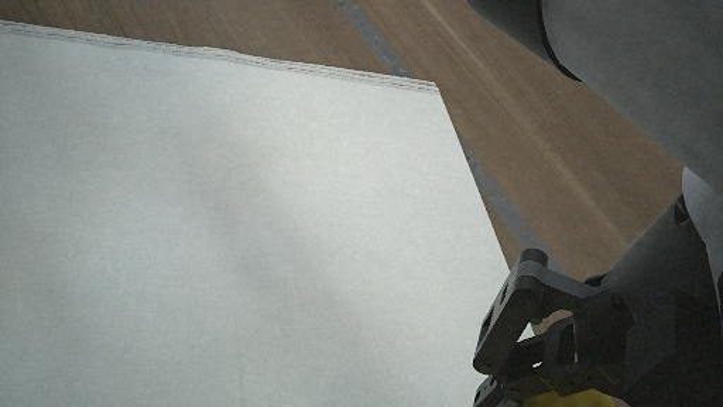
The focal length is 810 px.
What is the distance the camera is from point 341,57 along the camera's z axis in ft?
2.335

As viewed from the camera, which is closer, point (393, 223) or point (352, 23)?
point (393, 223)

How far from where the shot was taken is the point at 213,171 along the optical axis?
56.9cm

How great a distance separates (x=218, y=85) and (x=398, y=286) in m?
0.214

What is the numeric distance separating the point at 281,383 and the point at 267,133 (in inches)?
8.28

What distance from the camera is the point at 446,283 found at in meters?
0.578

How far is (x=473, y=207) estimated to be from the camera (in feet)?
2.103

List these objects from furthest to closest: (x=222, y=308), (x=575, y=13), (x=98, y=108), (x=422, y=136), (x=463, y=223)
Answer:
(x=422, y=136), (x=463, y=223), (x=98, y=108), (x=222, y=308), (x=575, y=13)

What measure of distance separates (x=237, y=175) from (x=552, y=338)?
0.947 feet

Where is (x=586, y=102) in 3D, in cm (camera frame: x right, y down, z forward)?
(22.5, -10.1, 80.5)

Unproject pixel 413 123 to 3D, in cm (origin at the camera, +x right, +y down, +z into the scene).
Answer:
(4.4, -6.7, 68.3)

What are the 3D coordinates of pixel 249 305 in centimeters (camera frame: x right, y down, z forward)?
(-7.0, 6.4, 50.6)

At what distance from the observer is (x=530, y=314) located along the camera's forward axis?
32.5 centimetres

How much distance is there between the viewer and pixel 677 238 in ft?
0.923

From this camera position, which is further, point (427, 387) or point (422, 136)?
point (422, 136)

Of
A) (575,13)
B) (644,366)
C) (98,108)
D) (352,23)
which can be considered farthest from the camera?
(352,23)

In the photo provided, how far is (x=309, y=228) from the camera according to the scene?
56.6 centimetres

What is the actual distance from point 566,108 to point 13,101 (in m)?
0.497

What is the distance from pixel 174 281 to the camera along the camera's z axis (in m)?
0.499

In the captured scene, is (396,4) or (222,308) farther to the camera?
(396,4)

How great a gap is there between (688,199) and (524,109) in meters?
0.498

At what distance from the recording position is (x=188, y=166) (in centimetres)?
56.4

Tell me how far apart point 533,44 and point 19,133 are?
0.438 metres
